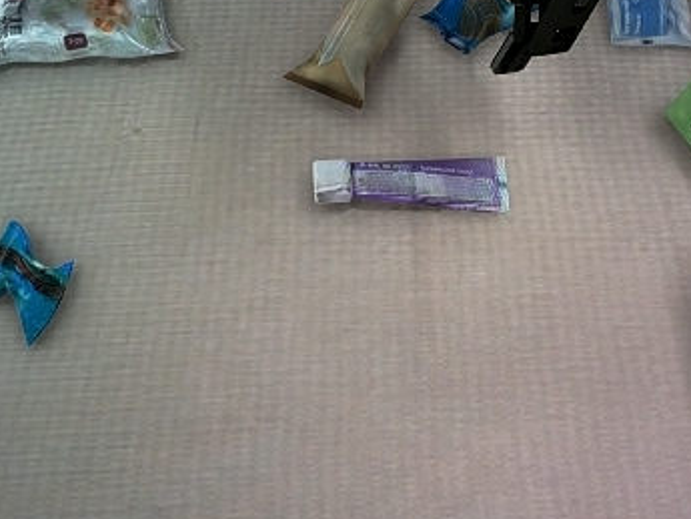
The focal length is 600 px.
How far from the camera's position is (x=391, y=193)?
1.556 ft

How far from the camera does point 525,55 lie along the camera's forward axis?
0.411 m

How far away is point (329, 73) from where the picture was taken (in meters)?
0.509

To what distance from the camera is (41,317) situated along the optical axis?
1.476ft

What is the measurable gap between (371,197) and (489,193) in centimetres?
9.9

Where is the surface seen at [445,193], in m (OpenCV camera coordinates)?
(0.080, -0.053, 0.482)

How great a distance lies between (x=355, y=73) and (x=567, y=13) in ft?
0.638

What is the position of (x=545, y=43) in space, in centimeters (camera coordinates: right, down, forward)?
(12.5, -13.6, 37.2)

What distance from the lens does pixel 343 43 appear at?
51.0cm

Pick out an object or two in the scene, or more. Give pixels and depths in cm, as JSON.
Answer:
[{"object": "beige snack wrapper", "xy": [369, 23], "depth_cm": 51.4}, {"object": "small blue snack wrapper", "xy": [27, 285], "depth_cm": 44.6}]

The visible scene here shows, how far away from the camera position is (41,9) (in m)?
0.528

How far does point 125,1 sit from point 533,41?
372 millimetres

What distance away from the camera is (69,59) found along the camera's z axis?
53.2 cm

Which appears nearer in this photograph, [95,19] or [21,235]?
[21,235]

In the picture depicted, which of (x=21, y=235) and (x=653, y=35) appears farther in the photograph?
(x=653, y=35)

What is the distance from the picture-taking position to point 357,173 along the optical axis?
46.8cm

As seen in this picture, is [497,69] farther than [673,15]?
No

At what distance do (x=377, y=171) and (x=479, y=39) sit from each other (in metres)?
0.174
